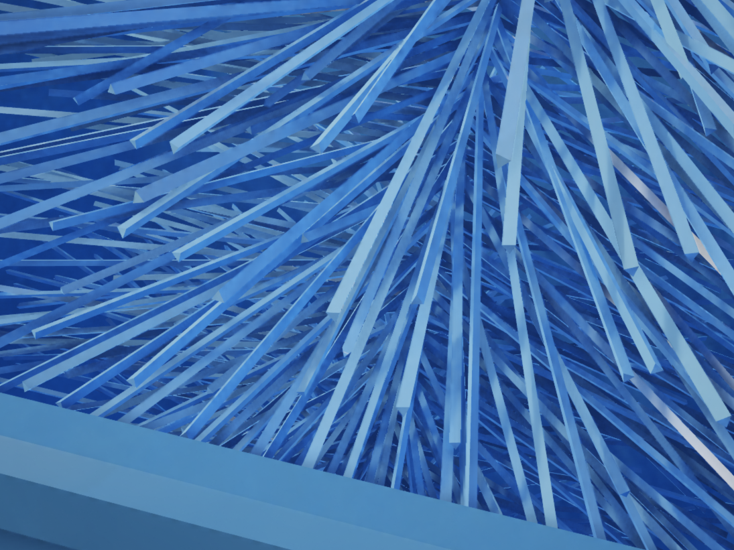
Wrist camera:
**Question:** Which is closer: the cleaning brush located at 405,343, the spot at 9,74?
**Answer:** the cleaning brush located at 405,343

**Question:** Which is closer: the spot at 368,435, the spot at 13,243?
**Answer:** the spot at 368,435

**Question:** Which is closer: the spot at 168,222, the spot at 215,439?
**Answer:** the spot at 215,439

**Question:** How much is the distance from the cleaning brush located at 405,343 to the spot at 368,435?
**Answer:** 0.012 meters

